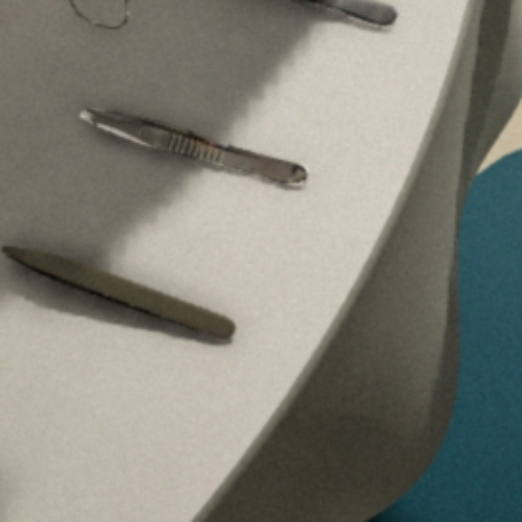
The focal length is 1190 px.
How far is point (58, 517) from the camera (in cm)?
39.3
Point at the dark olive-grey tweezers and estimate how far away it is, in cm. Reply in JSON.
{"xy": [79, 278], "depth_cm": 41.3}
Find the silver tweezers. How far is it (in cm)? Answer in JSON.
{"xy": [189, 139], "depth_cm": 43.8}
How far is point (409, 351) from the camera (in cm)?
52.9
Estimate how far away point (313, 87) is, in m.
0.446
